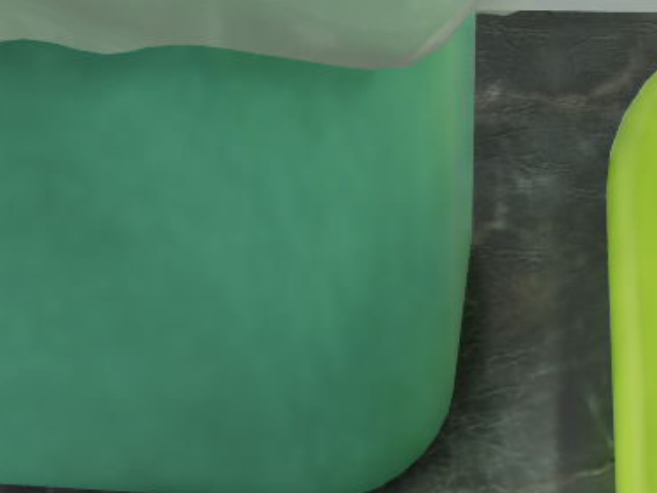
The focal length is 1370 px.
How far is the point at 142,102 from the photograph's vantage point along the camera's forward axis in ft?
0.870

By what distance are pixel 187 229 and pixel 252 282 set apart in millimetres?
23

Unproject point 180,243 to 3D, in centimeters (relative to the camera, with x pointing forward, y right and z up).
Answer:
(30.5, -3.2, 0.1)

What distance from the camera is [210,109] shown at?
0.265 meters

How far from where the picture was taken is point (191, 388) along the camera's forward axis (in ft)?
1.186

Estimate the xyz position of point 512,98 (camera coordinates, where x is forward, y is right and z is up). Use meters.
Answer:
(0.509, 0.069, 0.055)

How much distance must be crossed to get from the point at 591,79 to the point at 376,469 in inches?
7.37

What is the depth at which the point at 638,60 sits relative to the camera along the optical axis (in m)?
0.514

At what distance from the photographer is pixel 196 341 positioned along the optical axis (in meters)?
0.340

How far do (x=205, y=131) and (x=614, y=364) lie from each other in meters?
0.129

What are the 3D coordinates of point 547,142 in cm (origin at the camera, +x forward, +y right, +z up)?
(49.4, 7.9, 3.8)

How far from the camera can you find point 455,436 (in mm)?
425

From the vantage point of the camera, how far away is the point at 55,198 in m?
0.297

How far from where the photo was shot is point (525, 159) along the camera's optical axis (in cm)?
49.0

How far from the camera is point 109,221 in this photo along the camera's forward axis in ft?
0.989
